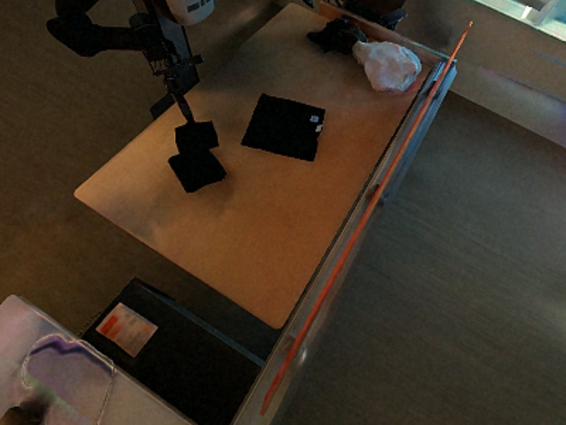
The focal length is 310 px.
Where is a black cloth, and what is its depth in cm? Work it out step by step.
Position in the image: (289, 128)
Edges: (251, 119), (319, 135)
Apparent size = √((319 − 251)² + (135 − 119)²) = 70 px
Actual size ≈ 31.0 cm
Depth = focal length × actual size / apparent size = 310 × 31.0 / 70 = 137.3 cm
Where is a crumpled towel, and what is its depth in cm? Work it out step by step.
Position in the image: (398, 72)
Edges: (386, 93), (407, 56)
Apparent size = √((407 − 386)² + (93 − 56)²) = 43 px
Actual size ≈ 20.7 cm
Depth = focal length × actual size / apparent size = 310 × 20.7 / 43 = 149.2 cm
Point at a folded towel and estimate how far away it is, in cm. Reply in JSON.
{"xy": [208, 136], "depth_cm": 113.2}
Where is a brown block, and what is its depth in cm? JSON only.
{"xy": [13, 424], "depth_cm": 79.2}
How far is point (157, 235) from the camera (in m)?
1.102
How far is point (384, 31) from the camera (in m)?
1.703
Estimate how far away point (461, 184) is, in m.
2.258
